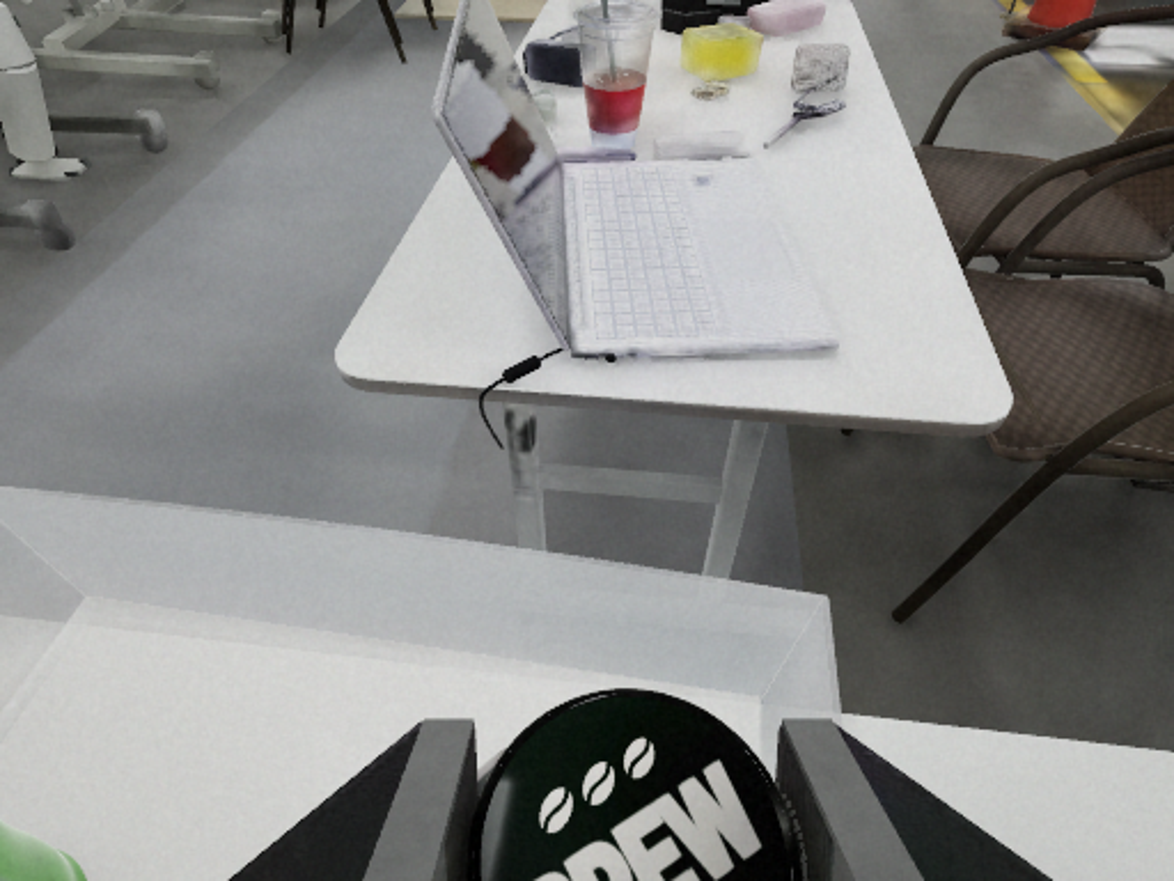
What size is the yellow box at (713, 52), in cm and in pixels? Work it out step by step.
Actual size ≈ 12.5 cm
Edges: (679, 57), (760, 46)
Size in pixels = sqrt((760 - 679)^2 + (57 - 46)^2) = 82 px
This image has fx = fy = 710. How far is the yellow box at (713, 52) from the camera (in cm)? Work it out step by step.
Depth = focal length * actual size / size in pixels = 710 * 12.5 / 82 = 108.2 cm
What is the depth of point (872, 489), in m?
1.409
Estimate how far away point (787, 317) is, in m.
0.653
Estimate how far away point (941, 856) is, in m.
0.065
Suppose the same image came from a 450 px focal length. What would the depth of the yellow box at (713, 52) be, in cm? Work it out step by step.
Depth = focal length * actual size / size in pixels = 450 * 12.5 / 82 = 68.6 cm
